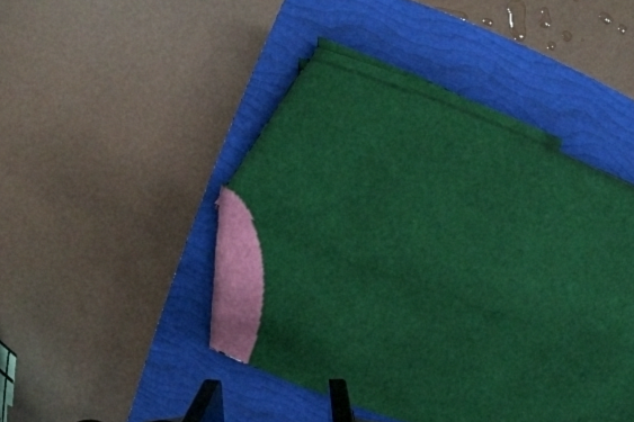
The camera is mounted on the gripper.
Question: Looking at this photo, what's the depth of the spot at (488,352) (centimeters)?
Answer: approx. 19.6 centimetres

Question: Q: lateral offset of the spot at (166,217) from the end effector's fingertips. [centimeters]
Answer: left 10.5 centimetres

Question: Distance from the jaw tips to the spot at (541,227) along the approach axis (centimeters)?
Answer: approx. 4.0 centimetres

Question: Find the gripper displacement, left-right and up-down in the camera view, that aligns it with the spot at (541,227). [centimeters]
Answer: right 12.2 centimetres / up 5.9 centimetres

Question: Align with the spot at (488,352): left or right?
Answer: right

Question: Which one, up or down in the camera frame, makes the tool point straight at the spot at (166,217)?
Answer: up

